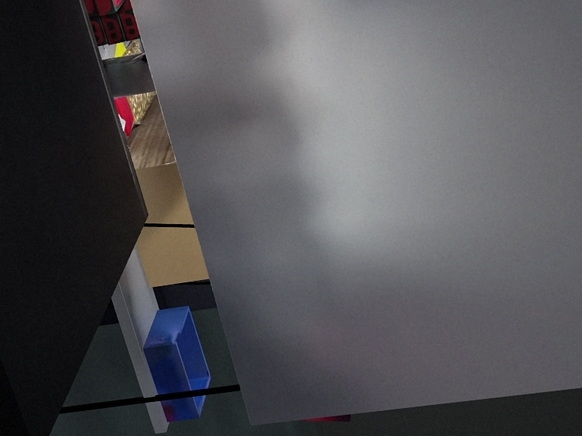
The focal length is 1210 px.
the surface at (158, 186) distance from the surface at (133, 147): 16 cm
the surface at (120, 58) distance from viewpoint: 286 cm
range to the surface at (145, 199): 293 cm
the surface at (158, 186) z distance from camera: 291 cm
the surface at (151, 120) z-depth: 312 cm
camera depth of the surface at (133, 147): 300 cm
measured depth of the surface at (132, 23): 286 cm
